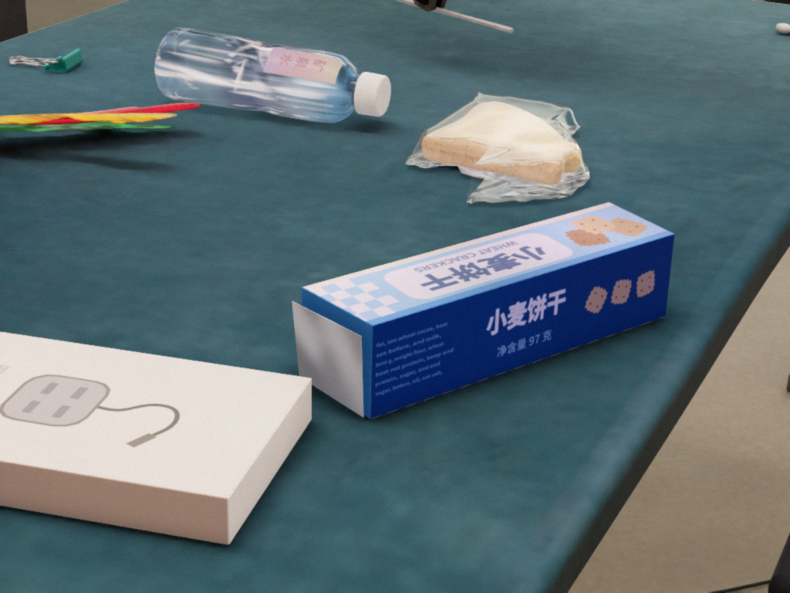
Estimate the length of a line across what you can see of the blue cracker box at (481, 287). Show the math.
Real size ≈ 7.4 cm
Endpoints: (469, 240), (505, 372)
Apparent size = sqrt((505 - 469)^2 + (372 - 240)^2) = 137 px
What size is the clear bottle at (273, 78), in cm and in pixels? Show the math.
Real size ≈ 15.8 cm
Endpoints: (155, 59), (353, 92)
Apparent size = sqrt((353 - 155)^2 + (92 - 59)^2) = 201 px
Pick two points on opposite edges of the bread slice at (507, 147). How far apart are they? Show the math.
Real size ≈ 11.3 cm
Endpoints: (415, 147), (579, 147)
Apparent size = 579 - 415 = 164 px
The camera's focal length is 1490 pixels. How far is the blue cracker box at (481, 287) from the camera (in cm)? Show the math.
Distance from the camera = focal length * real size / apparent size = 1490 * 7.4 / 137 = 80.5 cm
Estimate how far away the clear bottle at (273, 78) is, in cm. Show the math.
Distance from the camera = focal length * real size / apparent size = 1490 * 15.8 / 201 = 117.1 cm
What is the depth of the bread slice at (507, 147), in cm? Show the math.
Distance from the camera = focal length * real size / apparent size = 1490 * 11.3 / 164 = 102.7 cm
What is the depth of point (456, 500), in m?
0.642
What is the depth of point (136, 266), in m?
0.865
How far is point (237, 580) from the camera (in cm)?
58.5
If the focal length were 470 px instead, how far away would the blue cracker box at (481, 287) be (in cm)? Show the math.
Distance from the camera = focal length * real size / apparent size = 470 * 7.4 / 137 = 25.4 cm
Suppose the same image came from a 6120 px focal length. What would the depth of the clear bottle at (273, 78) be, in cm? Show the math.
Distance from the camera = focal length * real size / apparent size = 6120 * 15.8 / 201 = 481.1 cm
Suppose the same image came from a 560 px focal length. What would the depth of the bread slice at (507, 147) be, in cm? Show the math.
Distance from the camera = focal length * real size / apparent size = 560 * 11.3 / 164 = 38.6 cm
